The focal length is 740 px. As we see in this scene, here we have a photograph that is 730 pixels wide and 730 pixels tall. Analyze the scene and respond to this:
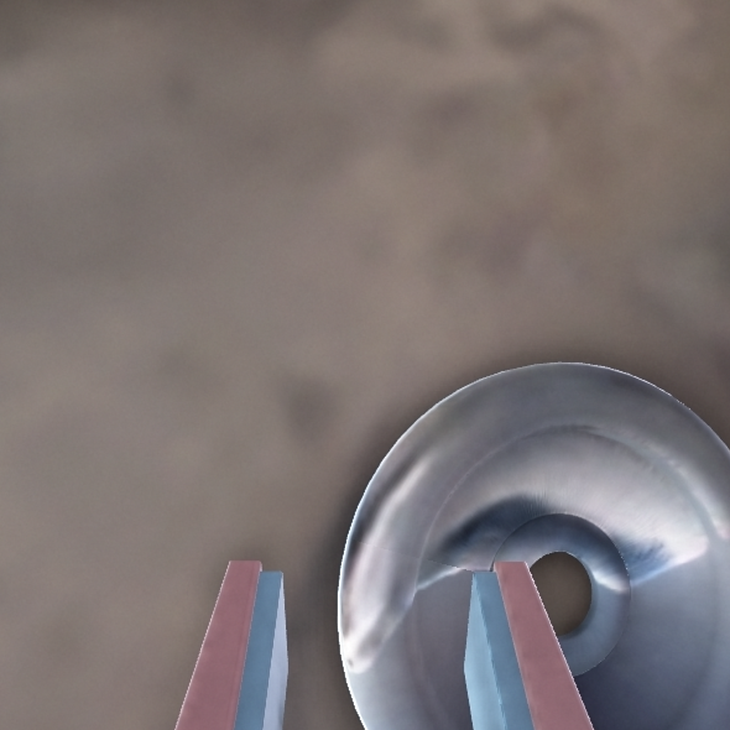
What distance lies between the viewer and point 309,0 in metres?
0.141

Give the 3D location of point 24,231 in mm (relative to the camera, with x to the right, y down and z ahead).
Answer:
(-57, -22, 123)

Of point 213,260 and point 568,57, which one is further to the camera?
point 568,57

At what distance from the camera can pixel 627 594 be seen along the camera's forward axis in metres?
0.141

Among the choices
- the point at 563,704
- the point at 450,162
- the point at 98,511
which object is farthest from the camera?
the point at 450,162

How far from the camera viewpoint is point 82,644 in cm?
11.8

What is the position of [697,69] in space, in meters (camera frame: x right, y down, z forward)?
(0.073, -0.065, 0.164)

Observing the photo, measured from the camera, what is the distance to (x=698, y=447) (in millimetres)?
139

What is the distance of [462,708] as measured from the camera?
0.126 meters

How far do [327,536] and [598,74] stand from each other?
11.0cm

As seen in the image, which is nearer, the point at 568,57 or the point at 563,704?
the point at 563,704

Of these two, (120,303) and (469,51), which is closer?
(120,303)

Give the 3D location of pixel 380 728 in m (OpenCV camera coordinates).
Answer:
(0.002, 0.059, 0.118)

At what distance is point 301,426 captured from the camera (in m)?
0.132

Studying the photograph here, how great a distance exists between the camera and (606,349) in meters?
0.150

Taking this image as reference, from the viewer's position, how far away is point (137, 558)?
122 mm

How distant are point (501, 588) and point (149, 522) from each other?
60mm

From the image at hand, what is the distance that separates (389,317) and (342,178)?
0.027 metres

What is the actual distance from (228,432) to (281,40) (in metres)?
0.074

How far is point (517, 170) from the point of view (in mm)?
149

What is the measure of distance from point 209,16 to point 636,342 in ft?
0.341

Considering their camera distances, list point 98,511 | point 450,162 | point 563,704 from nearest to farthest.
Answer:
point 563,704
point 98,511
point 450,162
